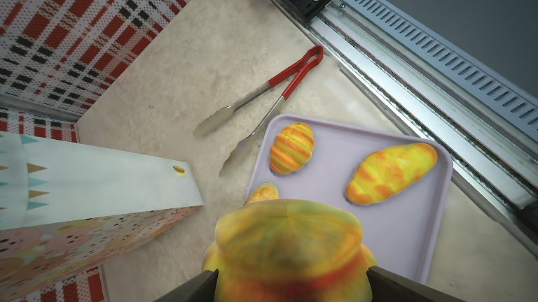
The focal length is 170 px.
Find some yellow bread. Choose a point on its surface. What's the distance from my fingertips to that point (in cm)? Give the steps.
Where the fingertips would meet: pixel (289, 282), depth: about 6.5 cm
Yellow bread: pixel (401, 164), depth: about 22.2 cm
Forward = object depth - fingertip depth = 22.2 - 6.5 = 15.7 cm
Right of the fingertips: about 16.3 cm
Down from the fingertips: about -3.2 cm
Straight-line distance = sqrt(forward^2 + right^2 + down^2) = sqrt(15.7^2 + 16.3^2 + (-3.2)^2) = 22.9 cm
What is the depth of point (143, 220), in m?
0.264
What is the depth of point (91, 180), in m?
0.221
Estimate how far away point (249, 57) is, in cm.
38.4
